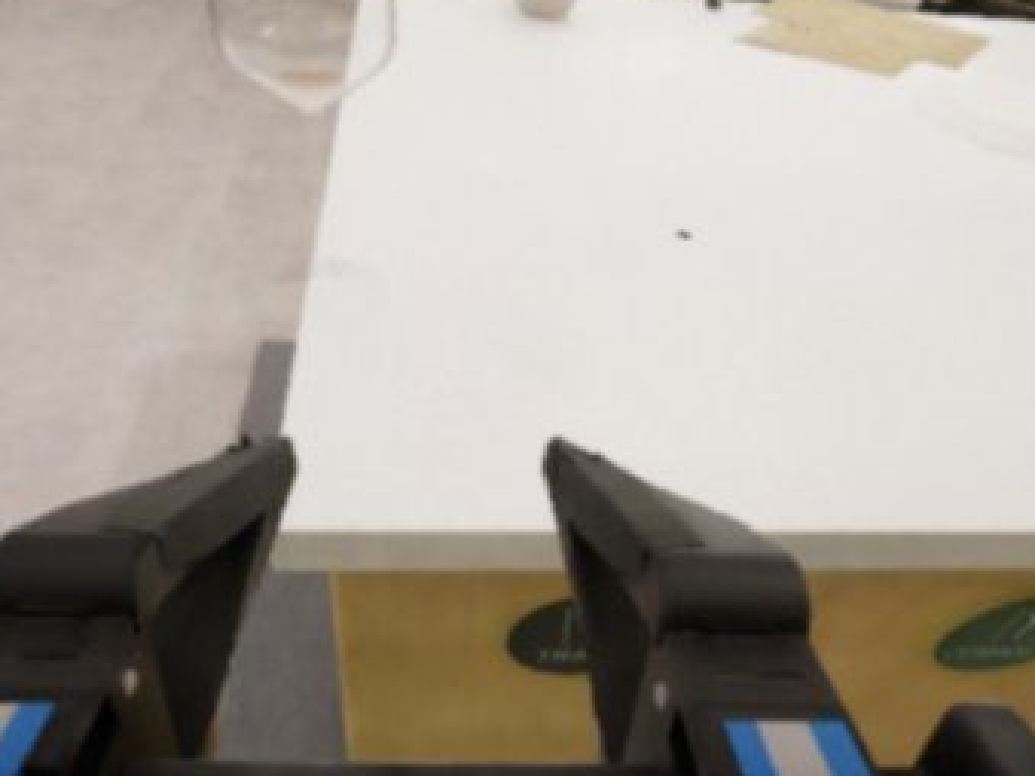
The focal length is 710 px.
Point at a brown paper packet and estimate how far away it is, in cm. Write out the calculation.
Location: (798, 41)
Edge pixels: (743, 33), (909, 64)
Size in the image = √((909 - 743)² + (64 - 33)²) = 169 px
True size ≈ 20.2 cm
Distance = focal length × true size / size in the image = 710 × 20.2 / 169 = 84.9 cm
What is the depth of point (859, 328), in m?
0.461
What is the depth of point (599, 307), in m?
0.457
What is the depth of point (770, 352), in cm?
43.5
